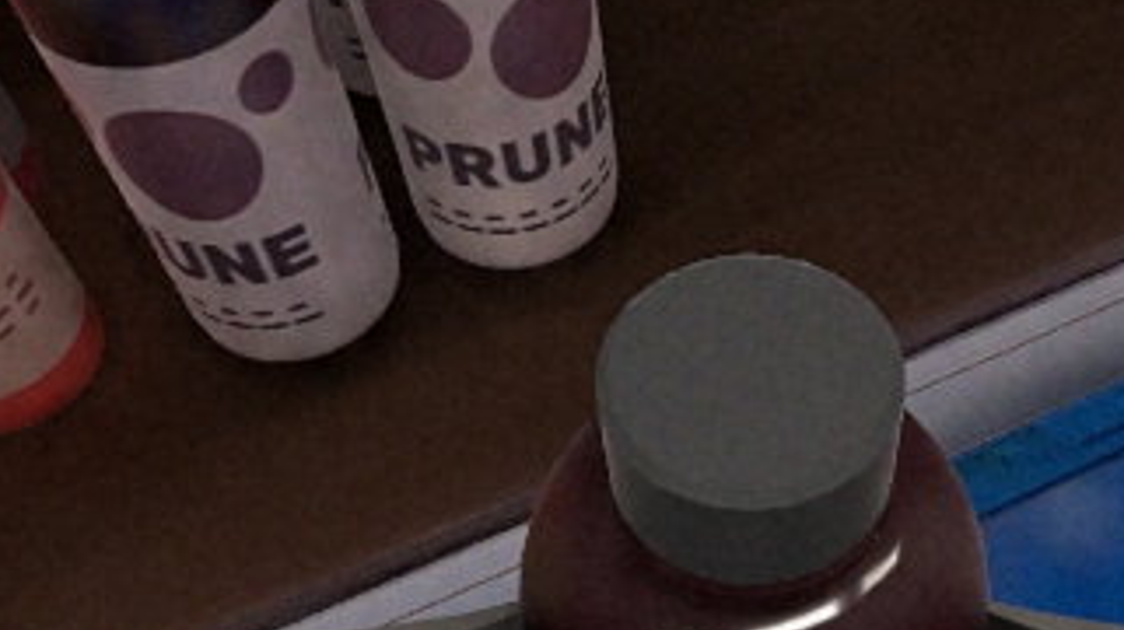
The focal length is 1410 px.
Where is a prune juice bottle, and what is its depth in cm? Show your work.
Position in the image: (516, 127)
Edges: (378, 88), (602, 59)
Apparent size = √((602 - 378)² + (88 - 59)²) = 226 px
Actual size ≈ 6.1 cm
Distance = focal length × actual size / apparent size = 1410 × 6.1 / 226 = 38.1 cm
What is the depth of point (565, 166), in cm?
40.7
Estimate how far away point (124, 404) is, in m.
0.421
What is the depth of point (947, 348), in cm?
41.6
